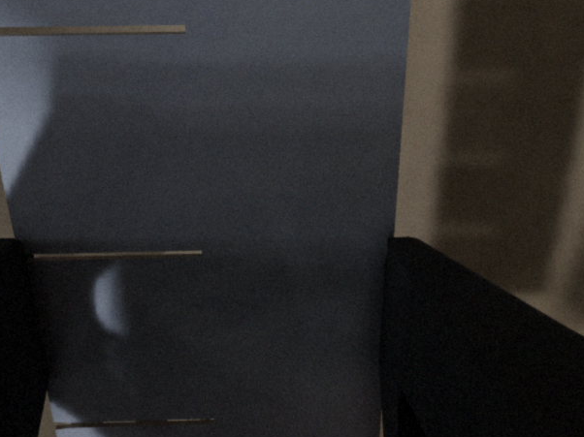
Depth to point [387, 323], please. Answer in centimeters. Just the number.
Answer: 7.5
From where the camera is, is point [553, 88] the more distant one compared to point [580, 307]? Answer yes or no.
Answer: No.
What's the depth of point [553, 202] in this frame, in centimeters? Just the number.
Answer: 22.4
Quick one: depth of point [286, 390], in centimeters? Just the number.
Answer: 8.4
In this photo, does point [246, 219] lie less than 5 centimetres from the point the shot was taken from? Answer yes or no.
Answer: No.
